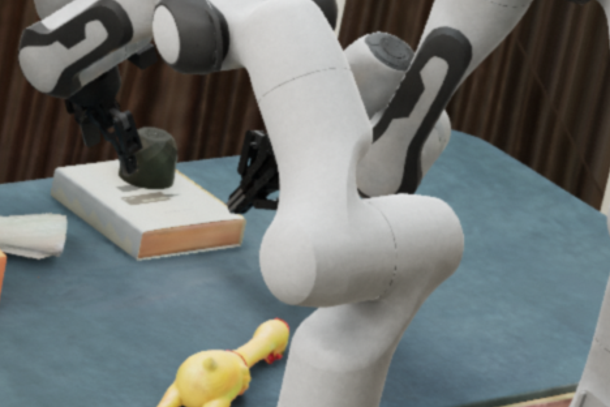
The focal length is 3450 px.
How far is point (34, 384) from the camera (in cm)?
408.7
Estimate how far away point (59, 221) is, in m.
4.39
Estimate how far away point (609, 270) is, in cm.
473.5
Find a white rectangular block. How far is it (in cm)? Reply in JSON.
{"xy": [138, 215], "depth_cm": 450.1}
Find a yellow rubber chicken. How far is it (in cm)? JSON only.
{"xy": [200, 390], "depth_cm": 407.1}
